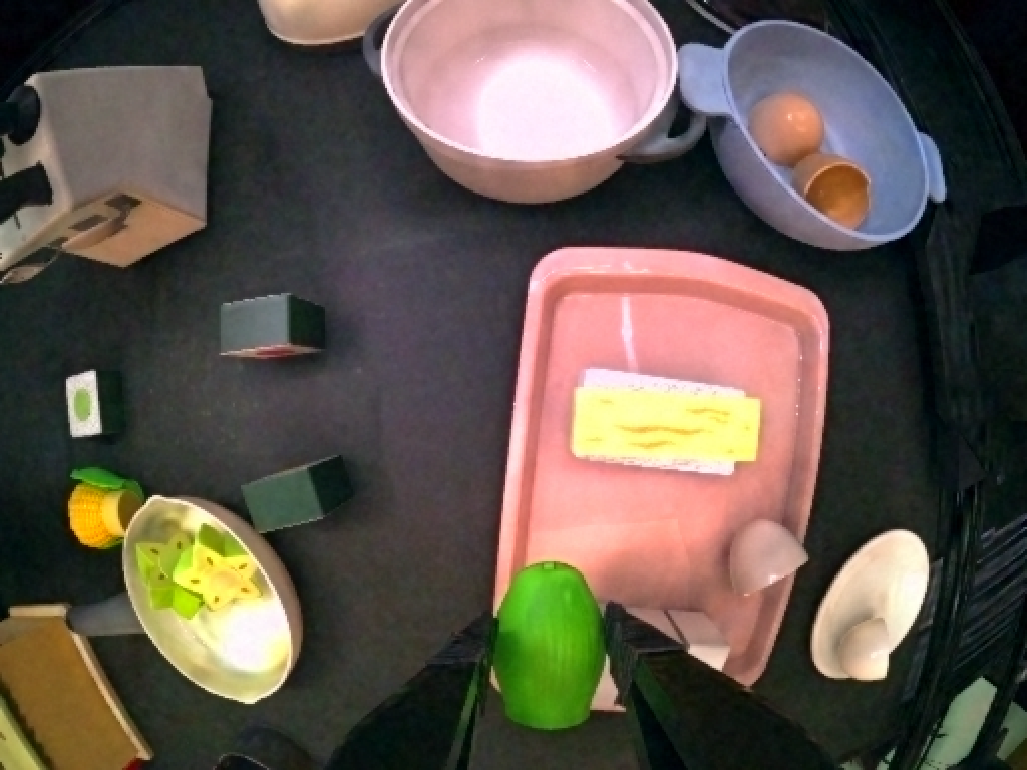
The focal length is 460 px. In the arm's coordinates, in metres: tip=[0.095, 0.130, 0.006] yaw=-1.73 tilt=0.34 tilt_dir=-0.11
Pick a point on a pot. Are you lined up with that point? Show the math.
Pot: at (552, 107)
Where the gripper would land: (539, 529)
Gap right in the image ~ 0.008 m
Gap up in the image ~ 0.202 m
Image right, in the arm's axes = (cos(yaw), sin(yaw)) = (cos(-1.73), sin(-1.73)) = (-0.159, -0.987)
Image up, in the arm's axes = (-sin(yaw), cos(yaw)) = (0.987, -0.159)
Move = gap right * image right + gap up * image up = 0.008 * (-0.159, -0.987) + 0.202 * (0.987, -0.159) = (0.198, -0.040) m
Target = tip + move = (0.095, 0.130) + (0.198, -0.040) = (0.293, 0.090) m
Length of the move = sqrt(0.198**2 + (-0.040)**2) = 0.202 m
Lined up (within 0.02 m)? 0.202 >= 0.02, so no
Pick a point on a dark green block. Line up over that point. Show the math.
Dark green block: at (257, 327)
Where the gripper would land: (539, 529)
Gap right in the image ~ -0.116 m
Gap up in the image ~ 0.089 m
Image right, in the arm's axes = (cos(yaw), sin(yaw)) = (cos(-1.73), sin(-1.73)) = (-0.159, -0.987)
Image up, in the arm's axes = (-sin(yaw), cos(yaw)) = (0.987, -0.159)
Move = gap right * image right + gap up * image up = -0.116 * (-0.159, -0.987) + 0.089 * (0.987, -0.159) = (0.106, 0.100) m
Target = tip + move = (0.095, 0.130) + (0.106, 0.100) = (0.201, 0.230) m
Length of the move = sqrt(0.106**2 + 0.100**2) = 0.146 m
Lined up to begin with (within 0.02 m)? 0.146 >= 0.02, so no
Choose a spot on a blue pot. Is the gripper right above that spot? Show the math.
Blue pot: at (897, 175)
Where the gripper would land: (539, 529)
Gap right in the image ~ 0.191 m
Gap up in the image ~ 0.174 m
Image right, in the arm's axes = (cos(yaw), sin(yaw)) = (cos(-1.73), sin(-1.73)) = (-0.159, -0.987)
Image up, in the arm's axes = (-sin(yaw), cos(yaw)) = (0.987, -0.159)
Move = gap right * image right + gap up * image up = 0.191 * (-0.159, -0.987) + 0.174 * (0.987, -0.159) = (0.141, -0.216) m
Target = tip + move = (0.095, 0.130) + (0.141, -0.216) = (0.236, -0.086) m
Length of the move = sqrt(0.141**2 + (-0.216)**2) = 0.258 m
Lined up (within 0.02 m)? 0.258 >= 0.02, so no
